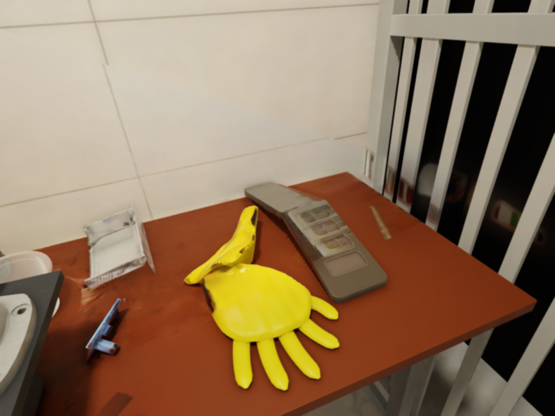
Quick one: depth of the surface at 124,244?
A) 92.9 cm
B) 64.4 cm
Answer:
B)
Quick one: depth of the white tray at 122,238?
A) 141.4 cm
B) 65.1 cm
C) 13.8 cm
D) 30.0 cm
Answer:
B)
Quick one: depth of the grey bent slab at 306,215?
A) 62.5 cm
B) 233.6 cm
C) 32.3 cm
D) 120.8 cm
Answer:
A)
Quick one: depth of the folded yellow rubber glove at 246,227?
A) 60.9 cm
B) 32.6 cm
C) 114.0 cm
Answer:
A)
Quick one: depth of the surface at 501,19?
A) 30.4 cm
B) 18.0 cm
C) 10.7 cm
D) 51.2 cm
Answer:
D)
